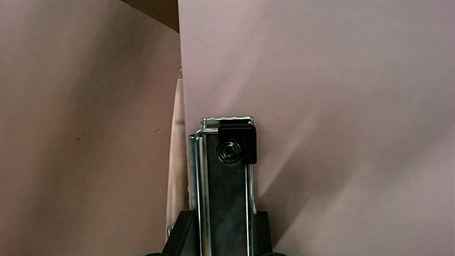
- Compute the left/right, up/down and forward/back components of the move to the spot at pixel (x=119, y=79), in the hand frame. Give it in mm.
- Left: 181 mm, then up: 33 mm, then forward: 391 mm
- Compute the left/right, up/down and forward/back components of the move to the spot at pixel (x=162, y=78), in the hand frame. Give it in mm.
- Left: 107 mm, then up: 38 mm, then forward: 350 mm
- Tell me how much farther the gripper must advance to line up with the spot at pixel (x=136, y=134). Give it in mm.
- 345 mm
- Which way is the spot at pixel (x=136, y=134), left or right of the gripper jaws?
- Left
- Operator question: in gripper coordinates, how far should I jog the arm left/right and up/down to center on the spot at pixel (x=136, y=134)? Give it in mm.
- Left: 145 mm, then down: 39 mm
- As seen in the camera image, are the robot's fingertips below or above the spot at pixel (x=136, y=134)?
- Below
